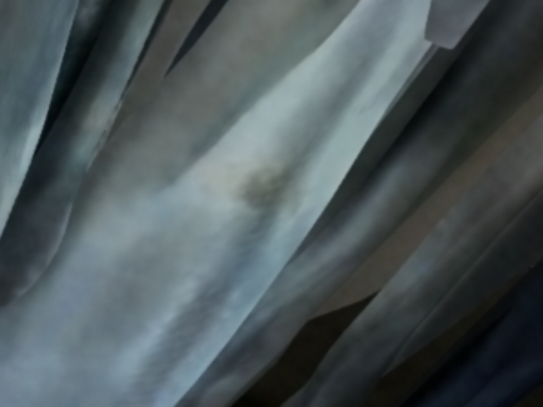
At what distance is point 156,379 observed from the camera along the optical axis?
1.670 ft

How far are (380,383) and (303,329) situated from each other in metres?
0.083

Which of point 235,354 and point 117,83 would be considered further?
point 235,354

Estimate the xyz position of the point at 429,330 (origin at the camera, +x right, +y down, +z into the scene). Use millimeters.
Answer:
(69, 56, 778)

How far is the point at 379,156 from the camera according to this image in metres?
0.547

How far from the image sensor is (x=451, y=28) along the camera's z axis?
414mm

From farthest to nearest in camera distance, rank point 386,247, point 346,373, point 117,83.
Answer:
1. point 386,247
2. point 346,373
3. point 117,83

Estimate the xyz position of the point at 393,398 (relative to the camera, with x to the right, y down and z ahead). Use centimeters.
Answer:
(10.3, 16.4, 149.2)

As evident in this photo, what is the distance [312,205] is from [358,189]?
0.332 feet

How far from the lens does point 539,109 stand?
2.161ft

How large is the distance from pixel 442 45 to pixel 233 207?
7.5 centimetres

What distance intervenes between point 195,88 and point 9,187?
7.5cm

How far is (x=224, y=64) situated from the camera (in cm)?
43.7

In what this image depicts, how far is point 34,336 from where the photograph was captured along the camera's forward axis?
0.508m

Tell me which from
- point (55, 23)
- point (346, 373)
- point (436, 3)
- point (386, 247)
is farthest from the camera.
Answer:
point (386, 247)

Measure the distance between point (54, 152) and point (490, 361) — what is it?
6.06 inches

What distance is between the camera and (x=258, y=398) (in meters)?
1.569

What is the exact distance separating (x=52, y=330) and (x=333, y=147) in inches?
4.39

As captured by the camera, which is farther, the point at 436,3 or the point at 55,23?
the point at 436,3

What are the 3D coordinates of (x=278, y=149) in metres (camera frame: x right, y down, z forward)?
(0.002, -0.013, 0.441)

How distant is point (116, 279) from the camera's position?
19.41 inches

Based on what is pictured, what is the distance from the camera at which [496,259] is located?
720 mm

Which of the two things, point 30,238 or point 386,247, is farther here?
point 386,247
